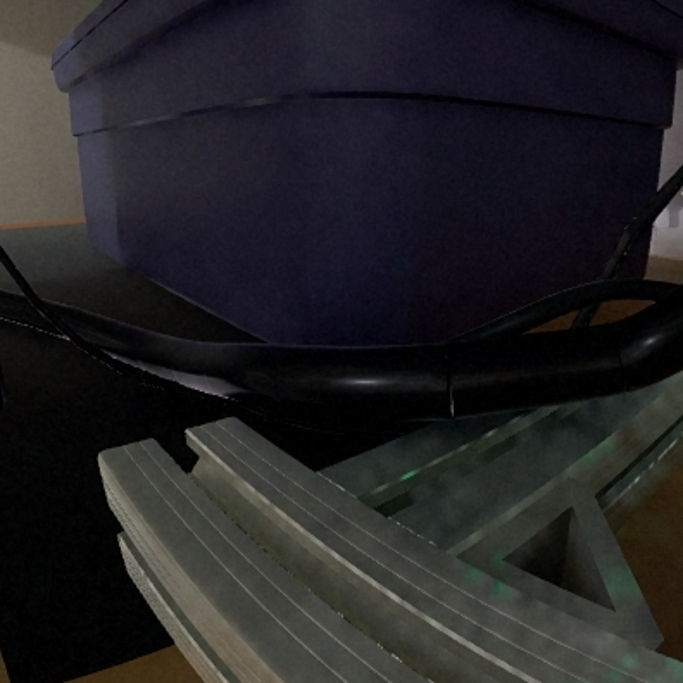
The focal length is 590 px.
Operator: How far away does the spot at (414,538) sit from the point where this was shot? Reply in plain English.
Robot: Approximately 0.100 m.
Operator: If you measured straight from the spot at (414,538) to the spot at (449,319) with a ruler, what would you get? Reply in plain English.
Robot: Just about 0.191 m.
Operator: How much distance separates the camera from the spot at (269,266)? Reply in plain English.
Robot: Roughly 0.285 m from the viewpoint.
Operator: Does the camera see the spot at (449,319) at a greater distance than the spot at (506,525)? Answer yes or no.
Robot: Yes
